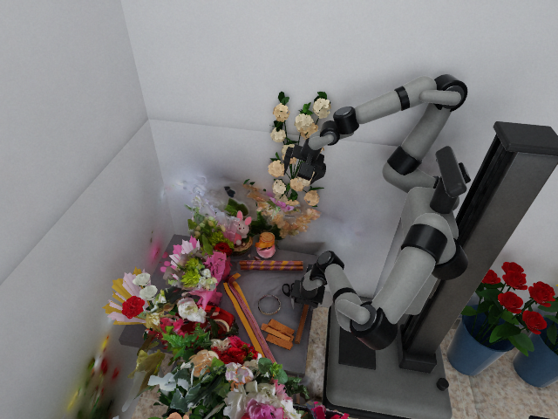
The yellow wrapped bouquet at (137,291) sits 1.2 m from the camera.
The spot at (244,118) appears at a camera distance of 1.2 m.
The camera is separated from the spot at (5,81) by 0.7 m.
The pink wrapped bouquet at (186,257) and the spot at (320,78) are 0.7 m apart.
